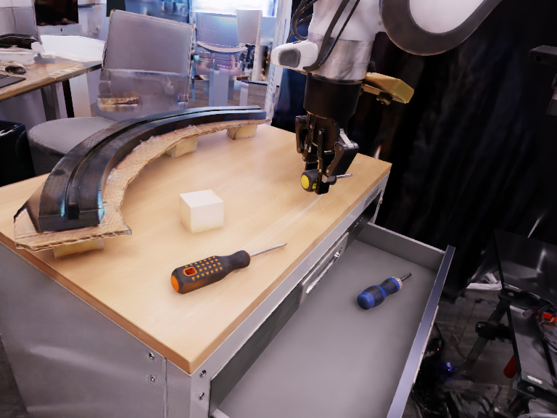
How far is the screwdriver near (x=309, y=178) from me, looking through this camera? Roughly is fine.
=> 23 in
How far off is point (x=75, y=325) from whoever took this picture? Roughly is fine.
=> 19 in
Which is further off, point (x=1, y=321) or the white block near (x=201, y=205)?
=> point (x=1, y=321)
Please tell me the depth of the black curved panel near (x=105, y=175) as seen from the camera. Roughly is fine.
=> 21 in
